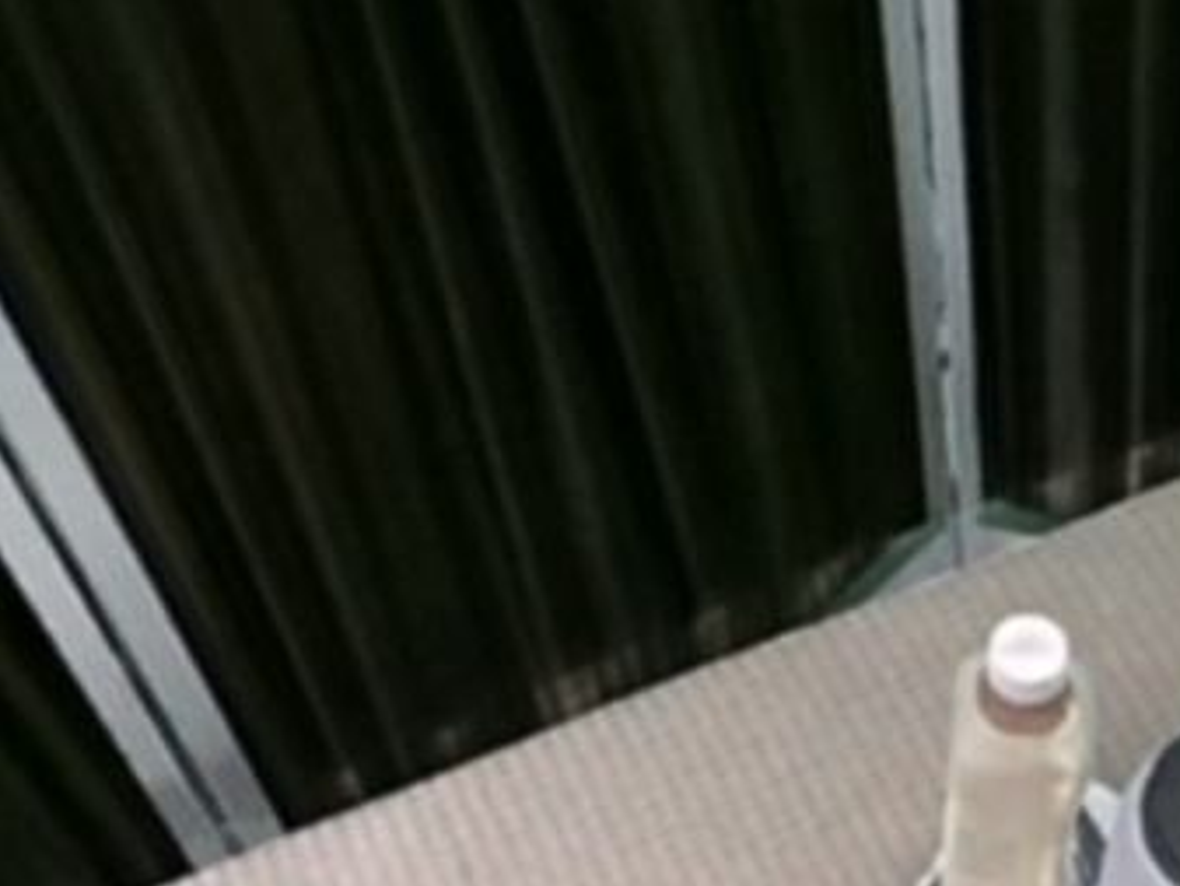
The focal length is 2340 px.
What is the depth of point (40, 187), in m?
1.086
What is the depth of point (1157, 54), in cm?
153.7
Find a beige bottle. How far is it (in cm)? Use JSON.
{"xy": [1010, 800], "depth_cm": 93.6}
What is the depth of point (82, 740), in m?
1.340
